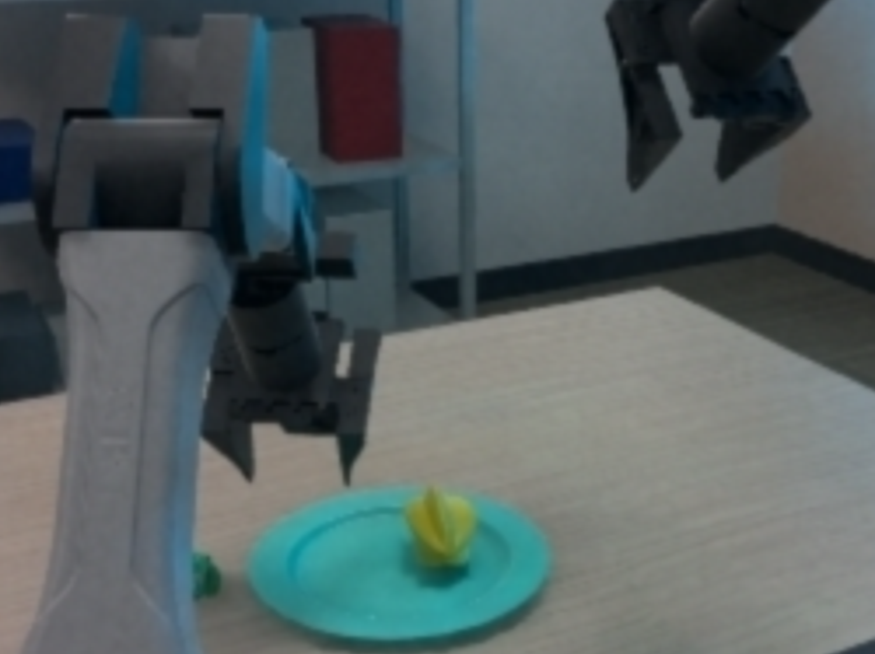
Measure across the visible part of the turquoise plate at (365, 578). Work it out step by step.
True size ≈ 24.4 cm
Edges: (249, 564), (549, 564)
Size in pixels = 549 − 249 = 300 px
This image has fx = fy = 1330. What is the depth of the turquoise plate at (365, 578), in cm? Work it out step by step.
Distance = focal length × true size ÷ size in pixels = 1330 × 24.4 ÷ 300 = 108.2 cm
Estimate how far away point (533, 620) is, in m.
1.04
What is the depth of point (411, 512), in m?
1.09
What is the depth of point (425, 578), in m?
1.08
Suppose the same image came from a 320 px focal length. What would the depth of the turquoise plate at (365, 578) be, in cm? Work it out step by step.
Distance = focal length × true size ÷ size in pixels = 320 × 24.4 ÷ 300 = 26.0 cm
